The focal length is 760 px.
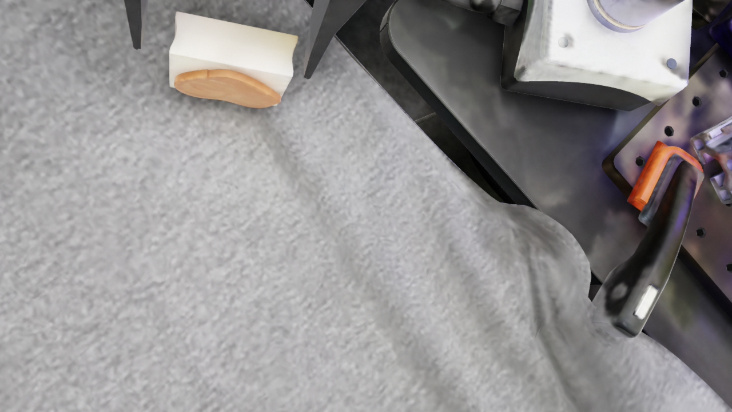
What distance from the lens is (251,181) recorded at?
363 millimetres

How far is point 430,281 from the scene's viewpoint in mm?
377

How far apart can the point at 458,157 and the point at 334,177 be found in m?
0.819

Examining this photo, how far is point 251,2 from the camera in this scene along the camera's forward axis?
0.372 metres

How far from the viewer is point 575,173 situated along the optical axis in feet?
1.328

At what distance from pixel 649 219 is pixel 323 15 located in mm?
198

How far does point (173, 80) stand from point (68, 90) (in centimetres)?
4.9

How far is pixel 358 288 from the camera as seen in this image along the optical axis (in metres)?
0.369

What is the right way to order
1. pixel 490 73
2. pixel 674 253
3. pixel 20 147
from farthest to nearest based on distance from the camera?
pixel 490 73
pixel 674 253
pixel 20 147

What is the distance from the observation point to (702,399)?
0.383 m

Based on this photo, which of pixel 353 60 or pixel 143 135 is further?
pixel 353 60

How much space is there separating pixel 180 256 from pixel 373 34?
0.862m

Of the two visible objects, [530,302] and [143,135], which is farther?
[530,302]

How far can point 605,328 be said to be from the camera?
371 millimetres

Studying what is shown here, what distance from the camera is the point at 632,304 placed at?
35.7cm

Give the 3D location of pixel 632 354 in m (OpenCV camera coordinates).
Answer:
(0.133, 0.074, 0.376)

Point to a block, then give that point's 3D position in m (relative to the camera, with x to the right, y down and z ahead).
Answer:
(201, 58), at (-0.068, -0.061, 0.312)

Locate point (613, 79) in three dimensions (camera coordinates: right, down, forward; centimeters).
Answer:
(12.0, -6.1, 36.6)
